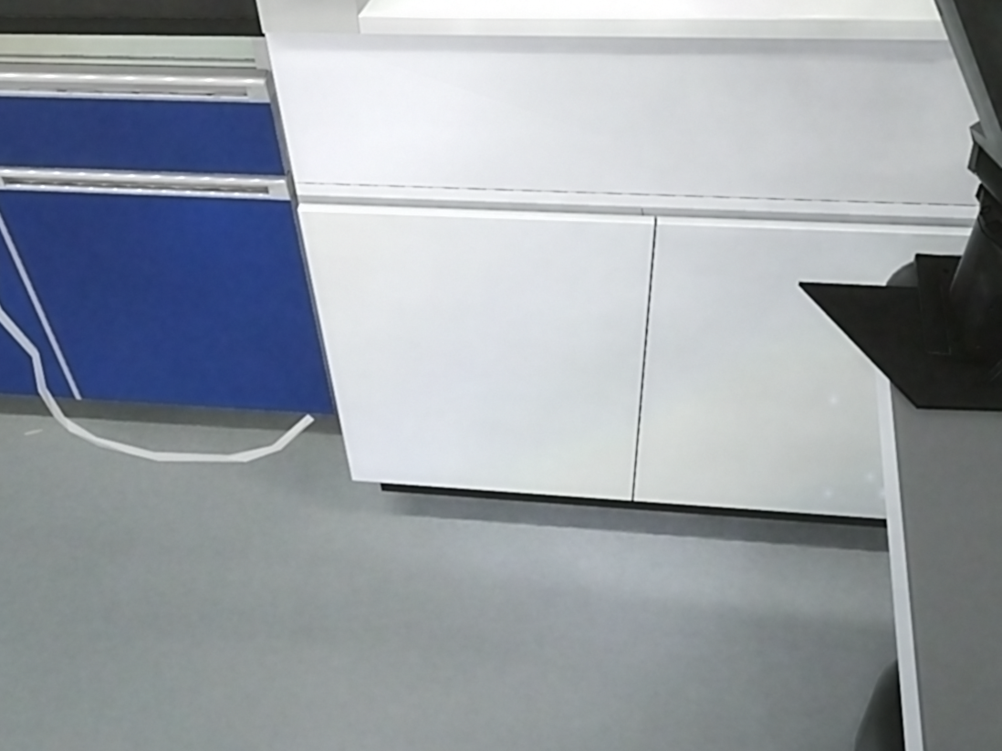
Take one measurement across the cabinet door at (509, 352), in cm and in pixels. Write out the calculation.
Actual span ≈ 37.2 cm
Endpoints: (325, 346), (643, 358)
Span in pixels = √((643 − 325)² + (358 − 346)²) = 318 px
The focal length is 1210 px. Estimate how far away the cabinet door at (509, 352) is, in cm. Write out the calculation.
Depth = focal length × actual span / span in pixels = 1210 × 37.2 / 318 = 141.5 cm
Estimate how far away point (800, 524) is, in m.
1.66
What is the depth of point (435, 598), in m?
1.63
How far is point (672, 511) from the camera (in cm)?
169.0
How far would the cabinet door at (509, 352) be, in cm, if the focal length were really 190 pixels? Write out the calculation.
Depth = focal length × actual span / span in pixels = 190 × 37.2 / 318 = 22.2 cm
